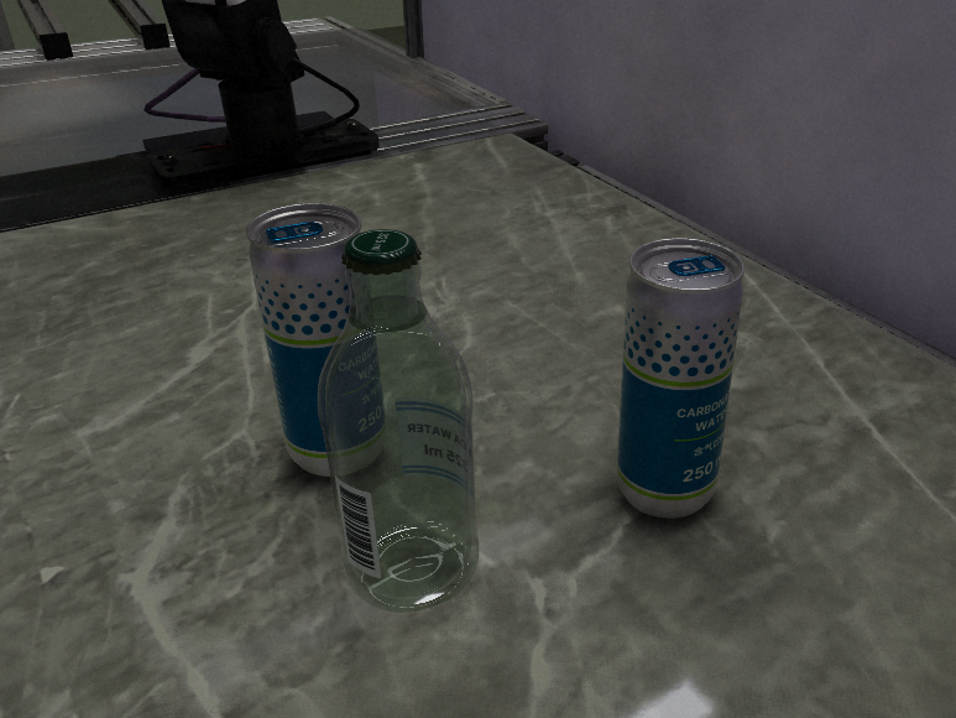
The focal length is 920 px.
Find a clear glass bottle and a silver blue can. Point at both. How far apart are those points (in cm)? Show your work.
Clear glass bottle: pixel (393, 555), depth ≈ 38.3 cm
Silver blue can: pixel (693, 333), depth ≈ 40.2 cm
Offset in the image plane ≈ 15.8 cm
Depth offset = 40.2 - 38.3 = 1.9 cm
Straight-line distance = sqrt(offset in the image plane^2 + depth offset^2) = sqrt(15.8^2 + 1.9^2) = 15.9 cm
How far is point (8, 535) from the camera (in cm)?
44.2
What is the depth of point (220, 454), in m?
0.498
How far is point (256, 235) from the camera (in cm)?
42.9
